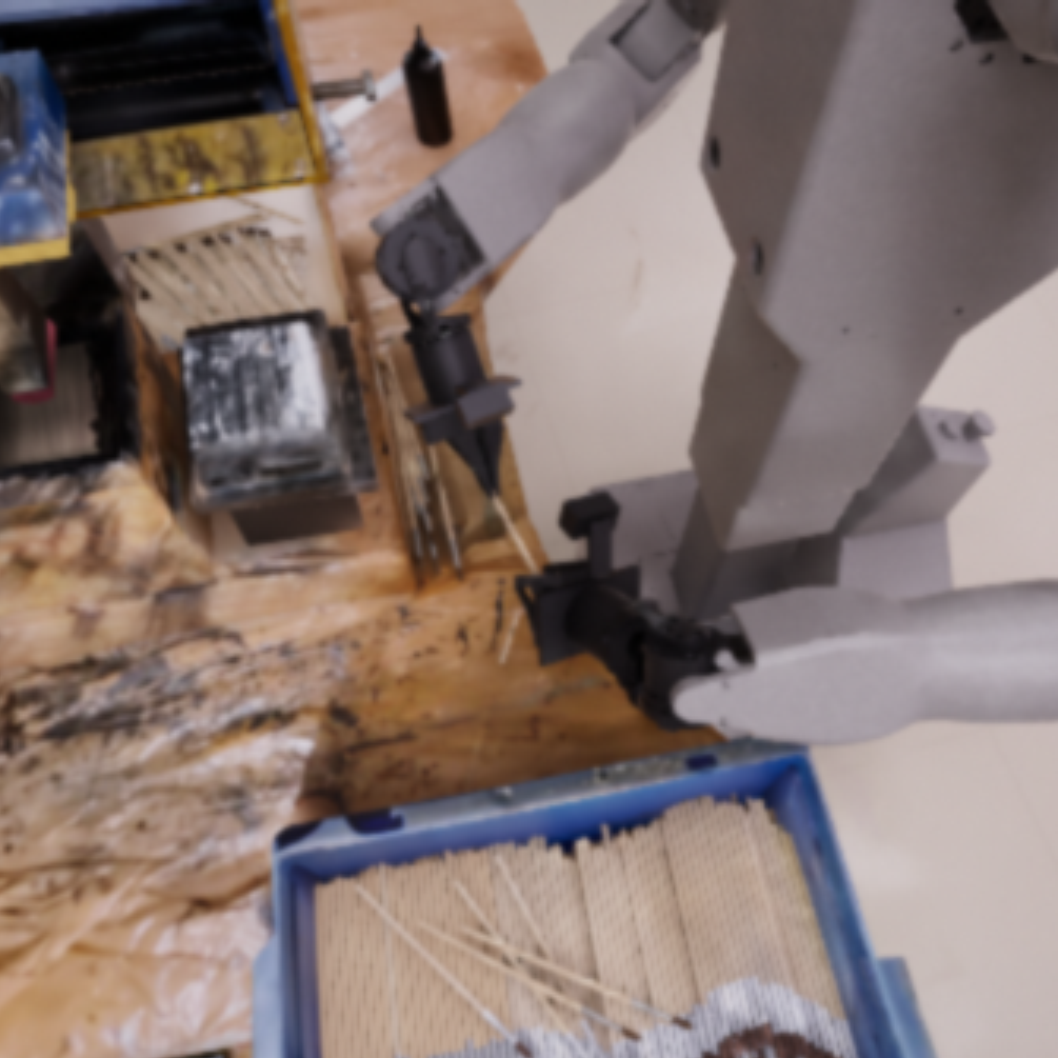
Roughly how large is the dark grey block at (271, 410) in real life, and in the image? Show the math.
True size ~ 20.5 cm
Edge pixels: (257, 316), (292, 539)
Size in the image = sqrt((292 - 257)**2 + (539 - 316)**2) = 226 px
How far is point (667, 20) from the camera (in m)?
0.932
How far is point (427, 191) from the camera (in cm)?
76.0
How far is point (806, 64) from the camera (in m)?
0.575
